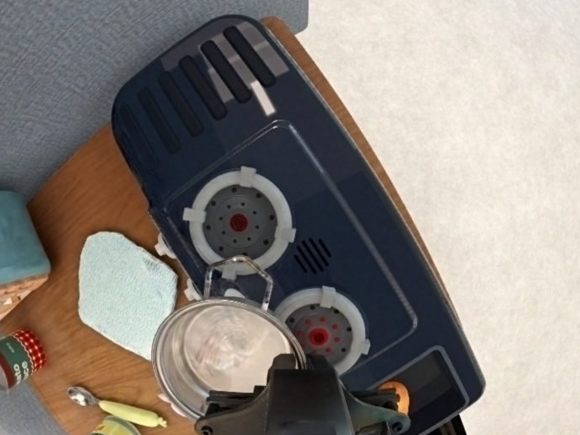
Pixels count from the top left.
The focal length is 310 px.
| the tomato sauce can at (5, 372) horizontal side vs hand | left |
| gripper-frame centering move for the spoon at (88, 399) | left by 11.0 in and down by 6.1 in |
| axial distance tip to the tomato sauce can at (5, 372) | 1.4 in |
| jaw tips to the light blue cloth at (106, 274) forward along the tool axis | 4.0 in |
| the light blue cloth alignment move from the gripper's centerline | left by 7.9 in and up by 1.2 in |
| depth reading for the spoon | 11.9 in |
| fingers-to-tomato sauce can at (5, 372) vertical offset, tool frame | down by 3.6 in |
